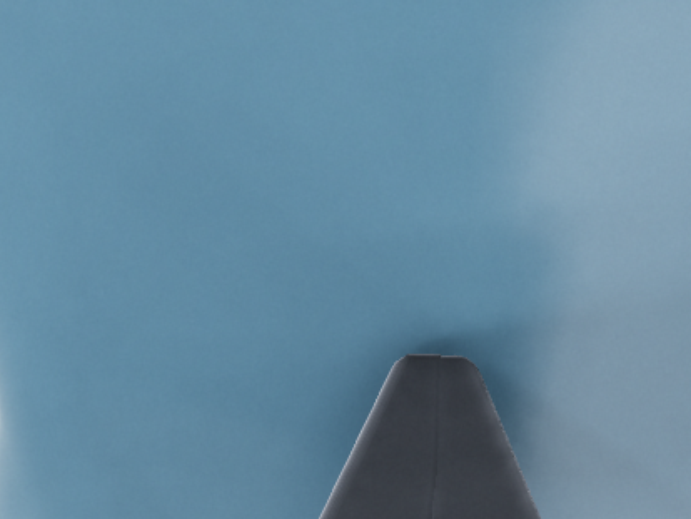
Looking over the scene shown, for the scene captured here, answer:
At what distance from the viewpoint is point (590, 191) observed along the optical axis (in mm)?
96

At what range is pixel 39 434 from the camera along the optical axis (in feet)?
0.328

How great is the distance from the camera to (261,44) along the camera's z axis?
0.086m

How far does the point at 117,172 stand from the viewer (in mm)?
89

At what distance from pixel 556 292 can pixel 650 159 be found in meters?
0.012

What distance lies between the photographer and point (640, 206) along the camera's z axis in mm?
97

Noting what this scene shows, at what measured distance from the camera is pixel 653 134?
9.4 centimetres

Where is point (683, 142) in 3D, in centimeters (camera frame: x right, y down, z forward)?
(2.3, -0.8, 9.5)

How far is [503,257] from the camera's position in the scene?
98mm

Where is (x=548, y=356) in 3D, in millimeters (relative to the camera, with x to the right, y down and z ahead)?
(15, 7, 104)

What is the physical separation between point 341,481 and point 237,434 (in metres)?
0.020

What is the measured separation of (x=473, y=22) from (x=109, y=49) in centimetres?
2.2

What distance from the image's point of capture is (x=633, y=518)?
0.386ft

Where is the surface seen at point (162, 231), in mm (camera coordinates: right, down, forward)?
(-12, -2, 92)

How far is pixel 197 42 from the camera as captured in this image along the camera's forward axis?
3.35 inches

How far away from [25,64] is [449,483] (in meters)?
0.035

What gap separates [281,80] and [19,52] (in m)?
0.015
